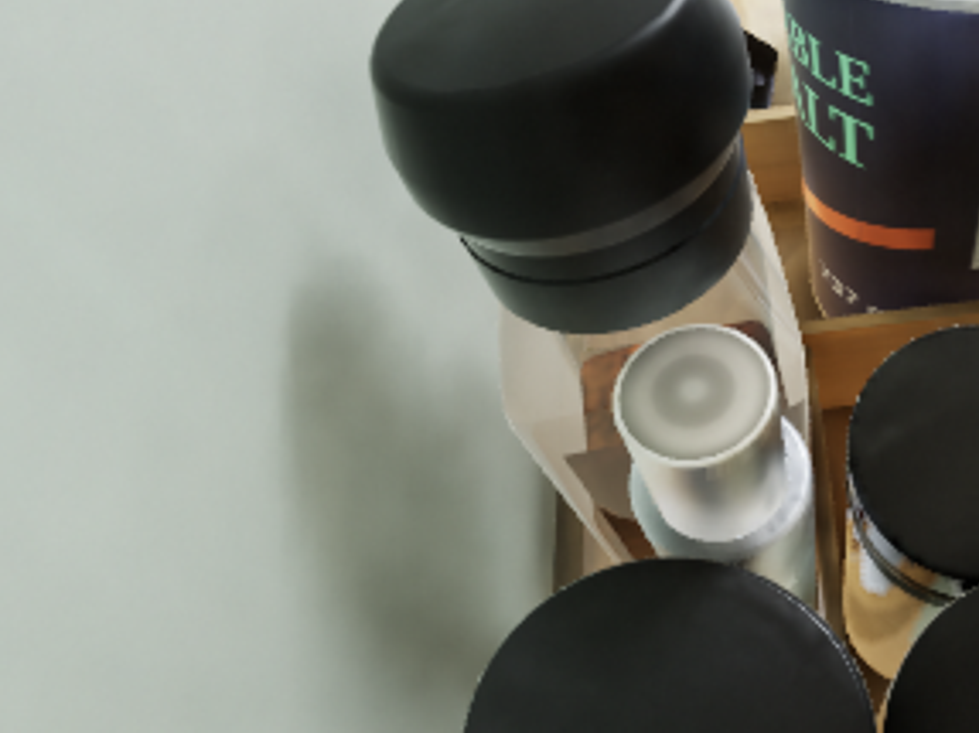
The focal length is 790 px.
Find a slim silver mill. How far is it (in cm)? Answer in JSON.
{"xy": [687, 499], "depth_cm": 9.0}
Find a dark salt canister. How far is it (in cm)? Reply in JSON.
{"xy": [956, 42], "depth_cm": 13.5}
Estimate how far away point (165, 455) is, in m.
0.08
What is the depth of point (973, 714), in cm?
9.7
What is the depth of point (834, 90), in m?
0.17
